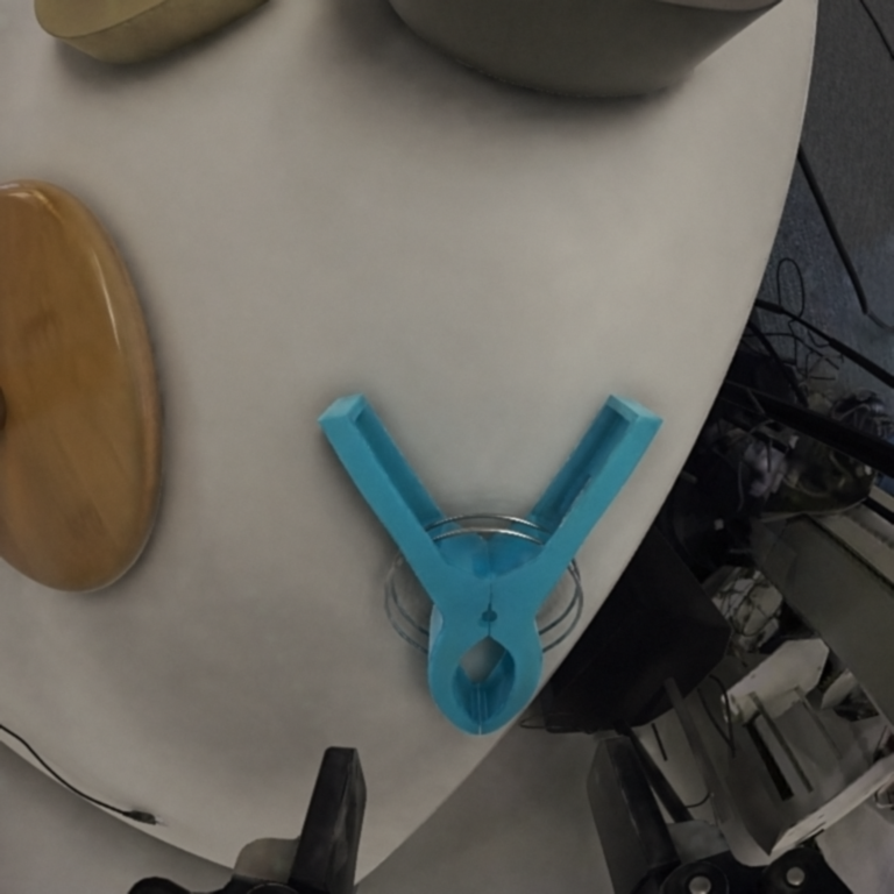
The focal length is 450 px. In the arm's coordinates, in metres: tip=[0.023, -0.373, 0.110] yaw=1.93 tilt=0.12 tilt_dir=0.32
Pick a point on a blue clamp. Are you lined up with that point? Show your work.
Blue clamp: pixel (458, 574)
Where the gripper would land: (468, 616)
Error right in the image ≈ -0.004 m
Error up in the image ≈ 0.034 m
Image right, in the arm's axes = (cos(yaw), sin(yaw)) = (cos(1.93), sin(1.93)) = (-0.352, 0.936)
Image up, in the arm's axes = (-sin(yaw), cos(yaw)) = (-0.936, -0.352)
Move = error right × image right + error up × image up = -0.004 × (-0.352, 0.936) + 0.034 × (-0.936, -0.352) = (-0.030, -0.016) m
New position = tip + move = (0.023, -0.373) + (-0.030, -0.016) = (-0.007, -0.389) m
Length of the move = √((-0.030)² + (-0.016)²) = 0.034 m
Lined up (within 0.02 m)? 0.034 ≥ 0.02, so no
